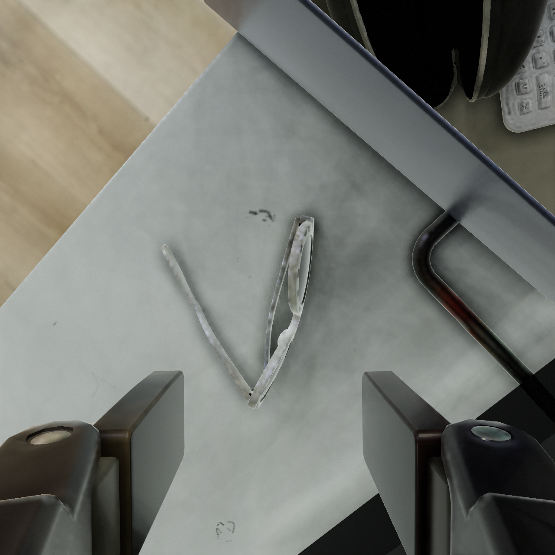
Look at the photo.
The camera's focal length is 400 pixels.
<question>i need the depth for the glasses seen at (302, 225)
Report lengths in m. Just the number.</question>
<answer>0.224</answer>
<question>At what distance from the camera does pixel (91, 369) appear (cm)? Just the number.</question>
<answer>28.3</answer>
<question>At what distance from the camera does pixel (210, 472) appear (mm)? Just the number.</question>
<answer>302</answer>
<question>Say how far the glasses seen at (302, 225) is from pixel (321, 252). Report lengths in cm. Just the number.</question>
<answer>3.8</answer>
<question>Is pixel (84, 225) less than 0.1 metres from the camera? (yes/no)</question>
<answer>no</answer>
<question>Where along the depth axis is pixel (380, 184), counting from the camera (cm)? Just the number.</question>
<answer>24.5</answer>
